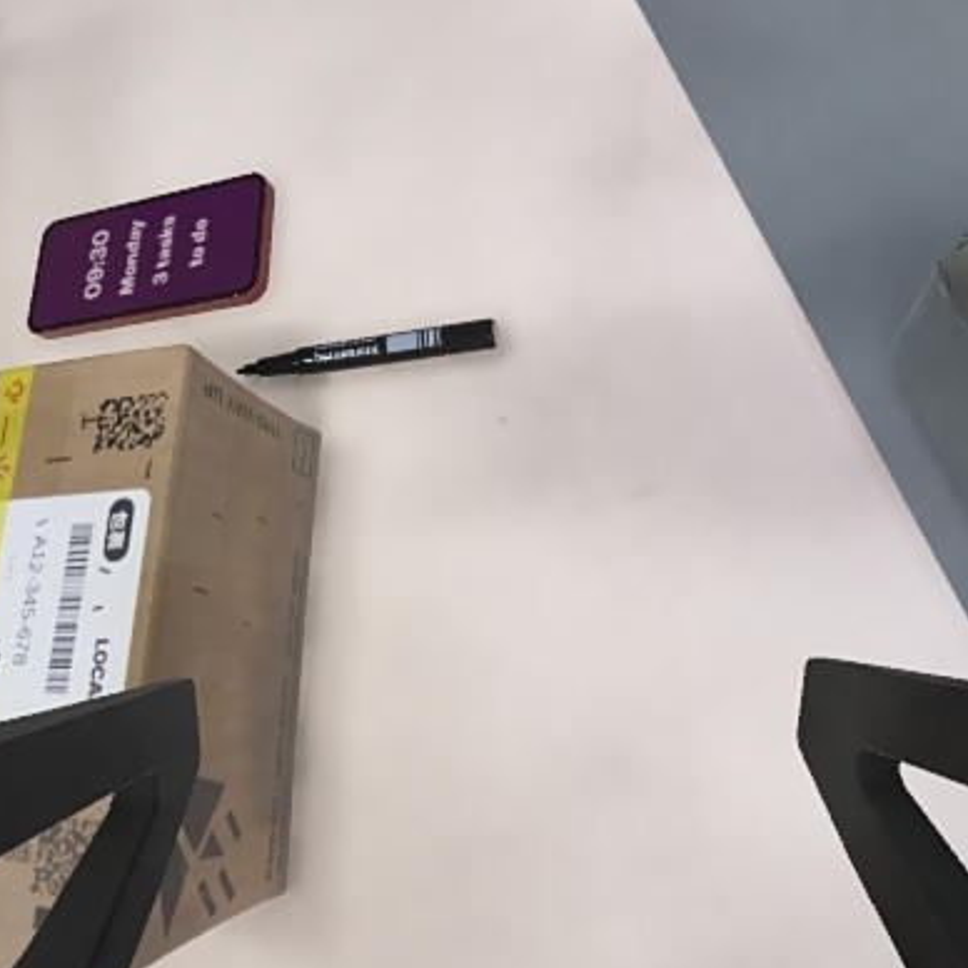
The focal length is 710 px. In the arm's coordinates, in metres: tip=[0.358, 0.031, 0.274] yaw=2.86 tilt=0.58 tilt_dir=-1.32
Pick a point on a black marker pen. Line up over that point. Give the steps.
Black marker pen: at (370, 348)
Where the gripper would land: (619, 685)
Gap right in the image ≈ -0.102 m
Gap up in the image ≈ 0.148 m
Image right, in the arm's axes = (cos(yaw), sin(yaw)) = (cos(2.86), sin(2.86)) = (-0.961, 0.278)
Image up, in the arm's axes = (-sin(yaw), cos(yaw)) = (-0.278, -0.961)
Move = gap right * image right + gap up * image up = -0.102 * (-0.961, 0.278) + 0.148 * (-0.278, -0.961) = (0.057, -0.171) m
Target = tip + move = (0.358, 0.031) + (0.057, -0.171) = (0.415, -0.140) m
Length of the move = sqrt(0.057^2 + (-0.171)^2) = 0.180 m
Lined up before the move (within 0.02 m)? 0.180 >= 0.02, so no
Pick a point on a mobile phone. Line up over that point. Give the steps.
Mobile phone: at (118, 250)
Where the gripper would land: (619, 685)
Gap right in the image ≈ -0.265 m
Gap up in the image ≈ 0.235 m
Image right, in the arm's axes = (cos(yaw), sin(yaw)) = (cos(2.86), sin(2.86)) = (-0.961, 0.278)
Image up, in the arm's axes = (-sin(yaw), cos(yaw)) = (-0.278, -0.961)
Move = gap right * image right + gap up * image up = -0.265 * (-0.961, 0.278) + 0.235 * (-0.278, -0.961) = (0.189, -0.300) m
Target = tip + move = (0.358, 0.031) + (0.189, -0.300) = (0.547, -0.269) m
Length of the move = sqrt(0.189^2 + (-0.300)^2) = 0.355 m
Lined up before the move (within 0.02 m)? 0.355 >= 0.02, so no
